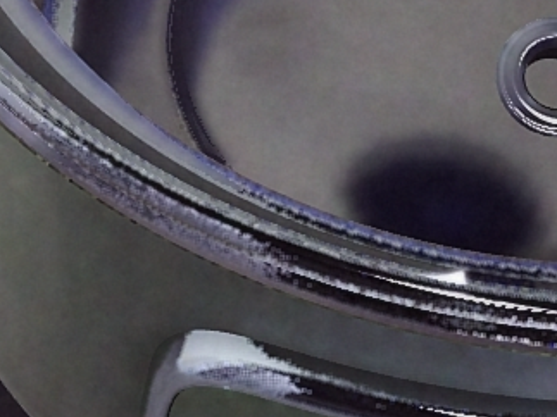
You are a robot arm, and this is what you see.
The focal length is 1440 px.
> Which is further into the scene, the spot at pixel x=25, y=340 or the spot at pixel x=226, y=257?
the spot at pixel x=25, y=340
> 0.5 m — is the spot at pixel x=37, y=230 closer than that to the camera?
yes
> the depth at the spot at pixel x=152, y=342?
0.214 m
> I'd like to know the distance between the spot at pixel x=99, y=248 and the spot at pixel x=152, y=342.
0.019 m
